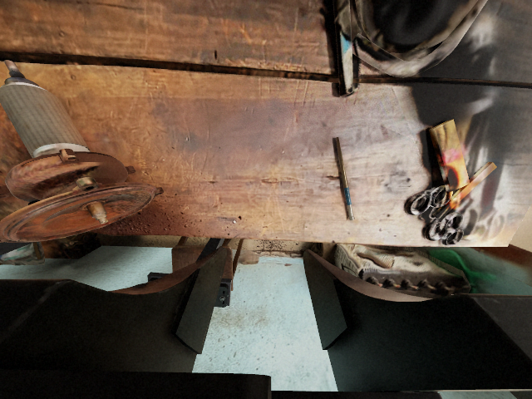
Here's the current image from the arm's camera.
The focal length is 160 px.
What's the real length of the flat yellow block, longest dimension? 14.3 cm.
Depth to the rusty pump, please. 21.6 cm.
Work out how far the flat yellow block is from the camera's viewpoint. 32.5 cm.
